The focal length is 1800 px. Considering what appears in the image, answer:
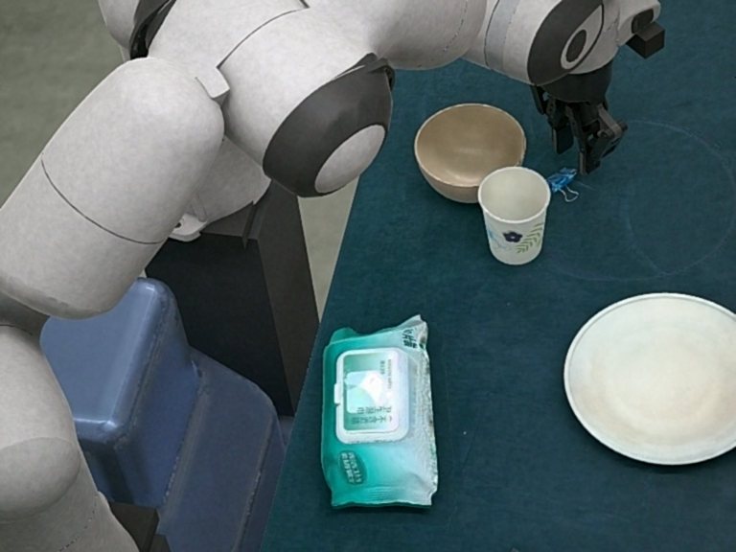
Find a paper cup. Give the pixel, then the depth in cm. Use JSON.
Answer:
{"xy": [514, 224], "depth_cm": 178.9}

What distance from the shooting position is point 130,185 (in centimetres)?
125.5

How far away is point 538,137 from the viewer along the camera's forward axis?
1.957 meters

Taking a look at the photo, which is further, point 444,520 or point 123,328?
point 123,328

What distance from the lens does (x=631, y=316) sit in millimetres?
1776

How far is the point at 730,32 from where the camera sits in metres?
2.030

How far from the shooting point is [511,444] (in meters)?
1.720

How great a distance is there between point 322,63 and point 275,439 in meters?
0.821

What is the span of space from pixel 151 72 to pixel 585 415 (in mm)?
636

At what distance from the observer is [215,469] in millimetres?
1943

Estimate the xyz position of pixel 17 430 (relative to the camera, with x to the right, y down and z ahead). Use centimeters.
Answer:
(-25.2, 11.1, 129.9)

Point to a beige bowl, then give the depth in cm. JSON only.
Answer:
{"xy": [454, 153], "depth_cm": 193.5}

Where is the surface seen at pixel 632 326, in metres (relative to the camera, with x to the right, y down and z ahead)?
(0.261, 0.050, 1.775)

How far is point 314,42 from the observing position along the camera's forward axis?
1.294 meters

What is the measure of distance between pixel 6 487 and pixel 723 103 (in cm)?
99.0

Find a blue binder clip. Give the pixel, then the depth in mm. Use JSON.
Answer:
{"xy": [563, 174], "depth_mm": 1909}

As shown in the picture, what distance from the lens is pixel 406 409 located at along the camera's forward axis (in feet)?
5.547

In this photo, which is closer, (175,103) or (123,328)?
(175,103)

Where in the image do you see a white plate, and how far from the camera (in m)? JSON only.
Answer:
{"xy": [651, 410], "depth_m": 1.723}

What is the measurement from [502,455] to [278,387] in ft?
1.567

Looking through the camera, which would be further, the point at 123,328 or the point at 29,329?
the point at 123,328
